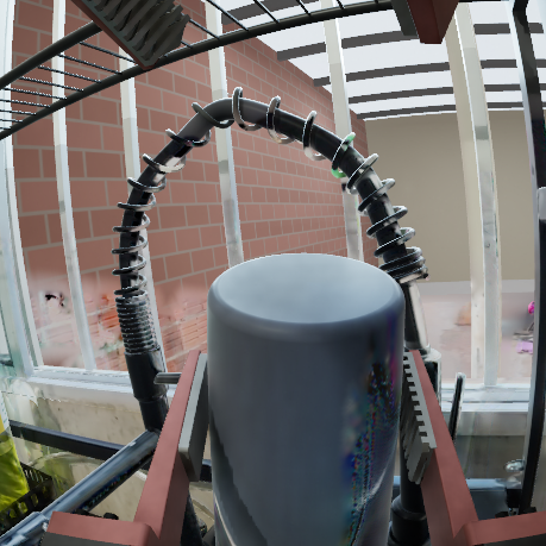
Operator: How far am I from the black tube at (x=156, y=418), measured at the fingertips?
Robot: 9in
